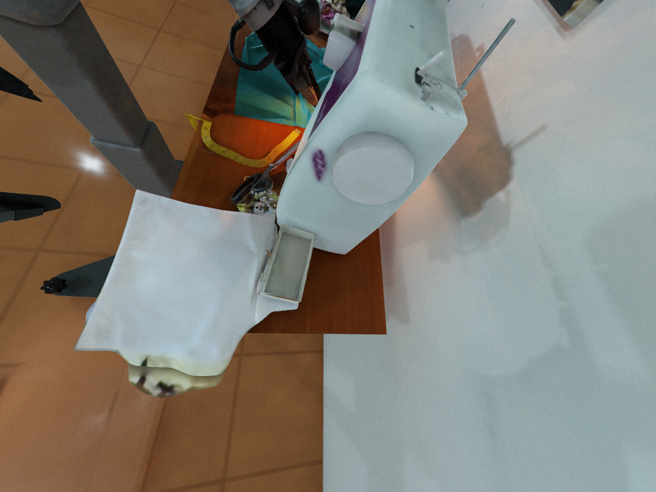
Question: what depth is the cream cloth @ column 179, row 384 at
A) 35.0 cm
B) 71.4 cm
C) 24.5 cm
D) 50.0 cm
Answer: C

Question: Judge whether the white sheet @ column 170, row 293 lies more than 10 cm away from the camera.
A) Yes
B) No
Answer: A

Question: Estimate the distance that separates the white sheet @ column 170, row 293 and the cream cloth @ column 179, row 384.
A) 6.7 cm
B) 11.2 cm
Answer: B

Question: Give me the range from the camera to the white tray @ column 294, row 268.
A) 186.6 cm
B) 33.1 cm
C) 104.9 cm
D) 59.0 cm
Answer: B

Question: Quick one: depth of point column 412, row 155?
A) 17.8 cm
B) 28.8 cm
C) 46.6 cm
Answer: A

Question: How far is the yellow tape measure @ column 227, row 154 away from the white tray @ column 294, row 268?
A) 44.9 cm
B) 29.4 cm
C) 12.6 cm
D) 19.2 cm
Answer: B

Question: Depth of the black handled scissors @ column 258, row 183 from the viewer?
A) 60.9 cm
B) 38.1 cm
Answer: B

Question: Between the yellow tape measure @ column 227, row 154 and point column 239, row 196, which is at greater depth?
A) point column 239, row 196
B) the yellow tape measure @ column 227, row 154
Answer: B

